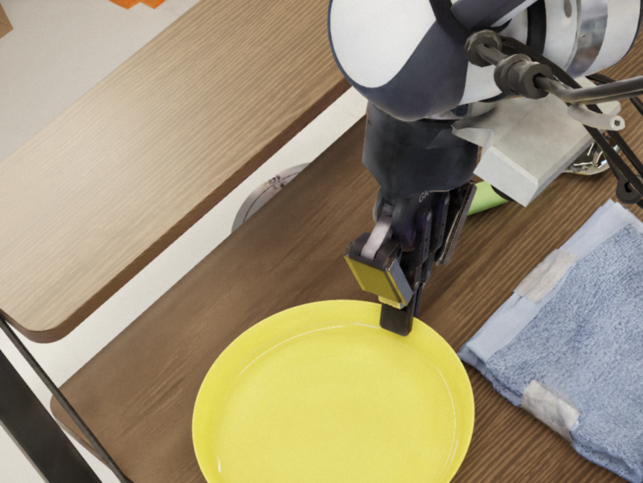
- the depth at point (x=431, y=331), in feet? Roughly is fine. Number only.
= 4
- Report the depth value at point (x=238, y=44). (Unit: feet) Roughly is fine. Number only.
= 4
- Please report the distance between the lens and point (x=151, y=143). (Unit: feet) Roughly is fine. Number only.
= 4
- How much distance separates the camera from point (x=142, y=60), in feet? Roughly is fine. Number only.
= 4
